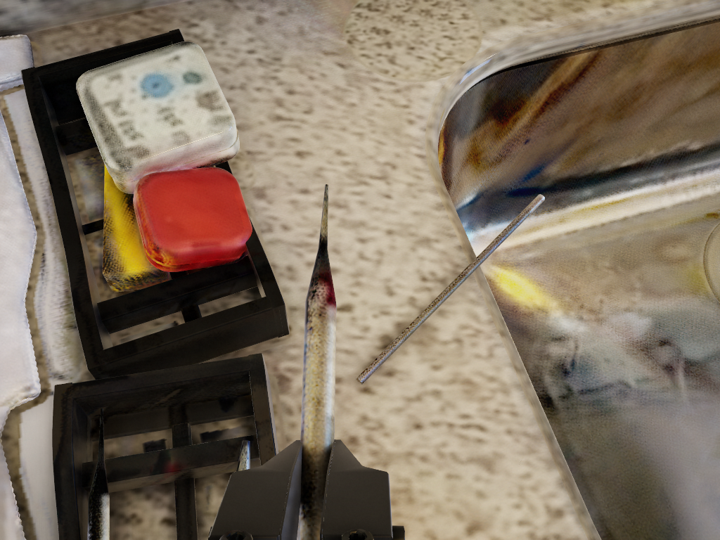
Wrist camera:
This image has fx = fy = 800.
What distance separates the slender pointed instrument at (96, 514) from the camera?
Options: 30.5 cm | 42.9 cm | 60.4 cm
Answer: 30.5 cm
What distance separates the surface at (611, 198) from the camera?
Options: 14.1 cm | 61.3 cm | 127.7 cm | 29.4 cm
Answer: 61.3 cm
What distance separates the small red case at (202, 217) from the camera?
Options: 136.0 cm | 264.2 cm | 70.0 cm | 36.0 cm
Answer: 36.0 cm
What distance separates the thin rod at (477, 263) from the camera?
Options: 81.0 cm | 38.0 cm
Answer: 38.0 cm
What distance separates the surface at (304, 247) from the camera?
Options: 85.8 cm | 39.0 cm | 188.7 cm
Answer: 39.0 cm
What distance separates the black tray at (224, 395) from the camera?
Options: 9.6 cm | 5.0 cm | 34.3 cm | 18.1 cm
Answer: 34.3 cm
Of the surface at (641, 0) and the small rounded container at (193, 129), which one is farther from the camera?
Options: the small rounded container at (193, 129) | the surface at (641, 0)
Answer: the surface at (641, 0)
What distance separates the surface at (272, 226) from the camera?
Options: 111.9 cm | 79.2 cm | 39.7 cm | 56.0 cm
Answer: 39.7 cm
